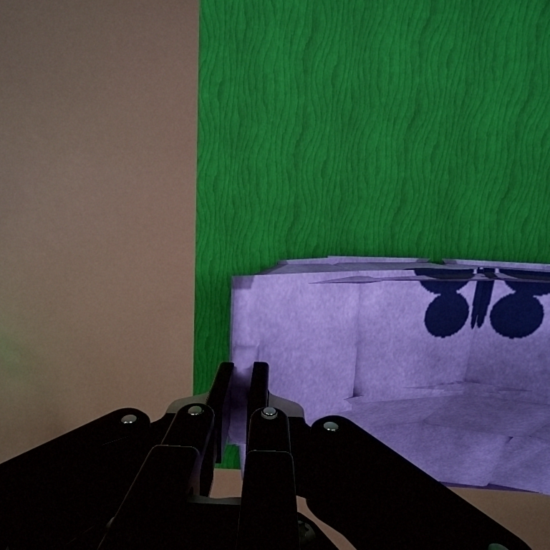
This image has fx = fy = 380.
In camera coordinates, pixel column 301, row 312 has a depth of 188 millimetres.
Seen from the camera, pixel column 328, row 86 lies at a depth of 268 millimetres.
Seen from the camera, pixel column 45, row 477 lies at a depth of 89 millimetres.
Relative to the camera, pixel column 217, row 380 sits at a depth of 141 millimetres.
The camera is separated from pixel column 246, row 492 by 80 millimetres.
